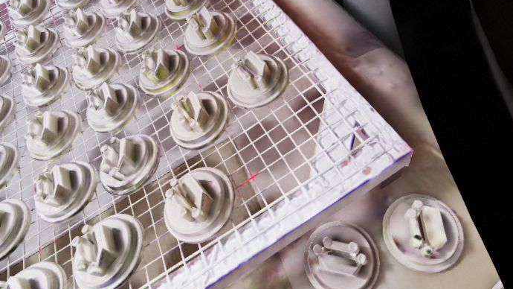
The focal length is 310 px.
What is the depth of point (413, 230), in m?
0.257
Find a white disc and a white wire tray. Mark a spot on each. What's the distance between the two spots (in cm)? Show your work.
White disc: pixel (195, 221), depth: about 25.5 cm
White wire tray: pixel (358, 176), depth: about 25.1 cm
Difference in the image plane: about 13.9 cm
Depth difference = 25.5 - 25.1 = 0.4 cm
Straight-line distance = sqrt(difference in the image plane^2 + depth difference^2) = sqrt(13.9^2 + 0.4^2) = 13.9 cm
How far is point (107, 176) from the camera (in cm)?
30.8
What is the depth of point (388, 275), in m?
0.269
